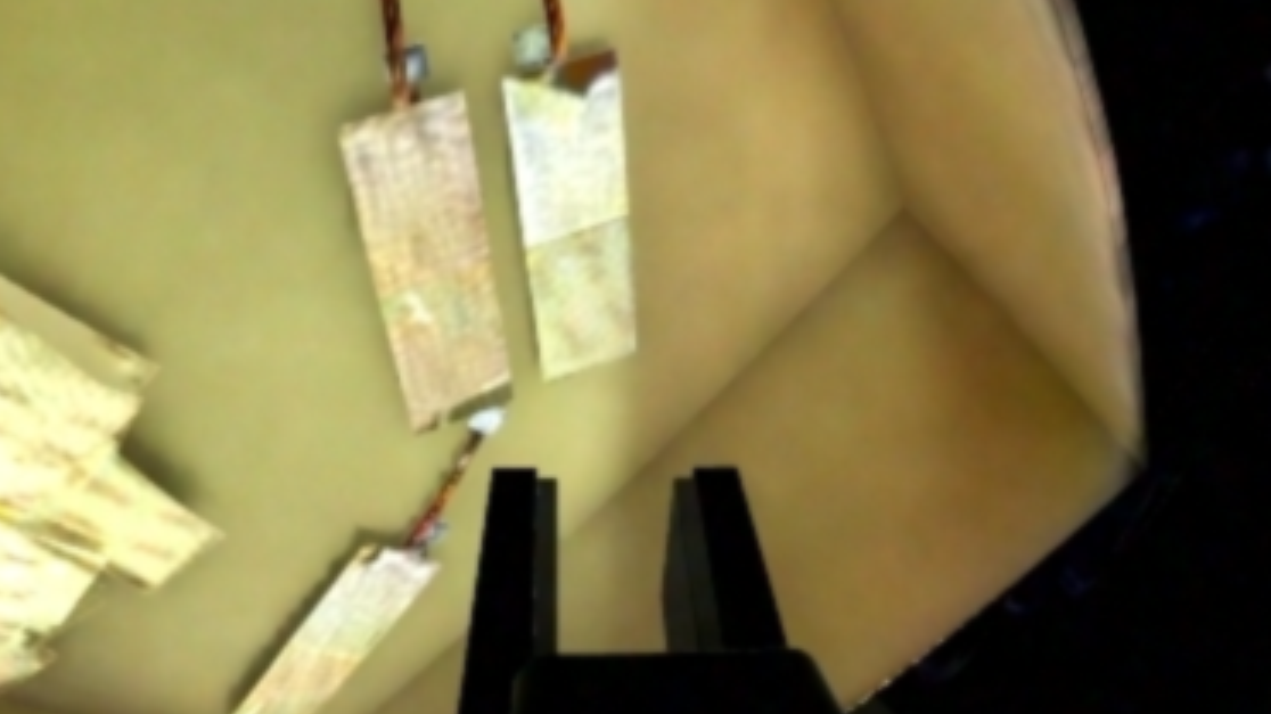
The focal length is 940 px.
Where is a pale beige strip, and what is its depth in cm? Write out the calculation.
Location: (394, 165)
Opposite edges: (345, 157), (470, 136)
Size in pixels = √((470 - 345)² + (157 - 136)²) = 127 px
Real size ≈ 2.3 cm
Depth = focal length · real size / size in pixels = 940 · 2.3 / 127 = 17.0 cm
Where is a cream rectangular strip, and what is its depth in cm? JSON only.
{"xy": [565, 275], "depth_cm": 18.9}
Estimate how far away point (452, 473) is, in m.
0.207
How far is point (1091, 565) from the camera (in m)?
0.425
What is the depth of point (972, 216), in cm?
18.9
